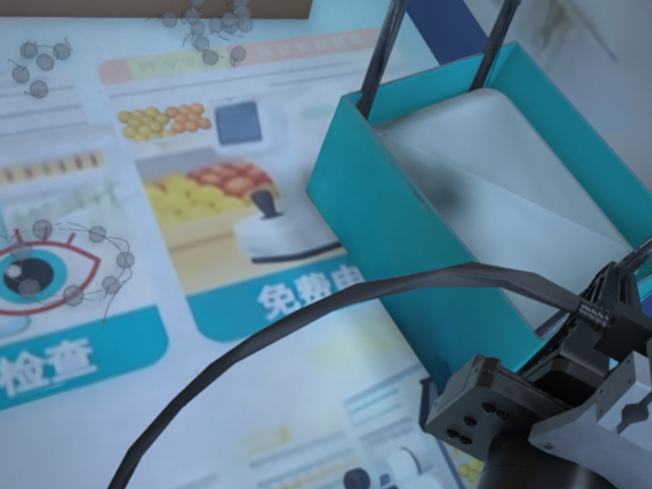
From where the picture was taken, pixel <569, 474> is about 281 millimetres away.
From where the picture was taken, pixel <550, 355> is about 305 millimetres away.
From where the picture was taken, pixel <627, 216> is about 540 millimetres away.
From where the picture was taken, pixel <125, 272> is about 520 millimetres away.
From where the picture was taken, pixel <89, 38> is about 615 millimetres away.
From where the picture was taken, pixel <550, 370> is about 297 millimetres away.
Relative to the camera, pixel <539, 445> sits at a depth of 283 millimetres.
